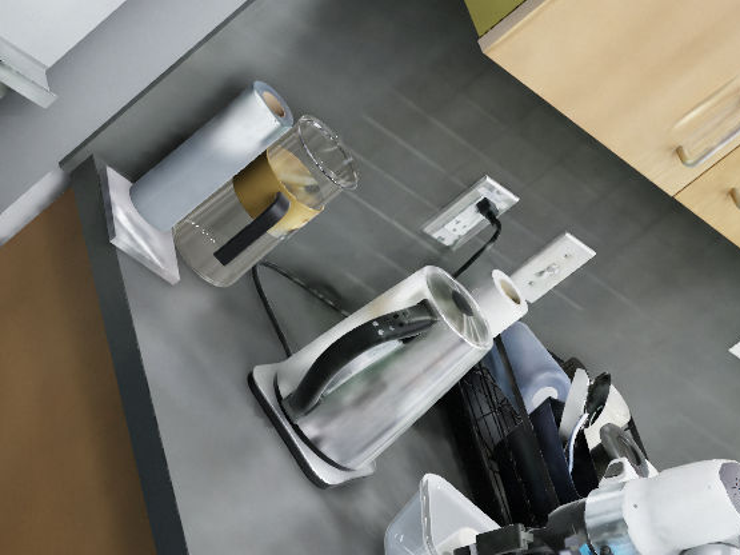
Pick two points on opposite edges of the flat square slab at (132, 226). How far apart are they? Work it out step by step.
Real size ≈ 13.7 cm
Opposite edges: (101, 190), (179, 279)
Size in pixels = √((179 - 101)² + (279 - 190)²) = 118 px
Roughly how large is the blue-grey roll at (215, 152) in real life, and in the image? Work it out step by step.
Real size ≈ 21.2 cm
Opposite edges: (140, 216), (281, 98)
Size in pixels = √((281 - 140)² + (216 - 98)²) = 184 px
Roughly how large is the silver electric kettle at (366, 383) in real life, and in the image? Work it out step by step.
Real size ≈ 25.0 cm
Opposite edges: (297, 433), (477, 305)
Size in pixels = √((477 - 297)² + (433 - 305)²) = 221 px
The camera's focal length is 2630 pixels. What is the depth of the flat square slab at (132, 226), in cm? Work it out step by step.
Depth = focal length × real size / size in pixels = 2630 × 13.7 / 118 = 305.3 cm
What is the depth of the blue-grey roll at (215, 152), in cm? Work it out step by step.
Depth = focal length × real size / size in pixels = 2630 × 21.2 / 184 = 303.0 cm
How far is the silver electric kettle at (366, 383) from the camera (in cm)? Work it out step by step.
Depth = focal length × real size / size in pixels = 2630 × 25.0 / 221 = 297.5 cm
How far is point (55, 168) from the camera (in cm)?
308.2
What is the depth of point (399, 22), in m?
3.04
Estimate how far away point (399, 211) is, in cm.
326.2
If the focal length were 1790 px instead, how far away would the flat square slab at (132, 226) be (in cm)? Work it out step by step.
Depth = focal length × real size / size in pixels = 1790 × 13.7 / 118 = 207.8 cm
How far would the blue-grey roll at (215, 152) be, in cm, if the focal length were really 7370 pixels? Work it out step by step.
Depth = focal length × real size / size in pixels = 7370 × 21.2 / 184 = 849.2 cm
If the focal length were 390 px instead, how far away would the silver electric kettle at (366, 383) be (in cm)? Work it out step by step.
Depth = focal length × real size / size in pixels = 390 × 25.0 / 221 = 44.1 cm
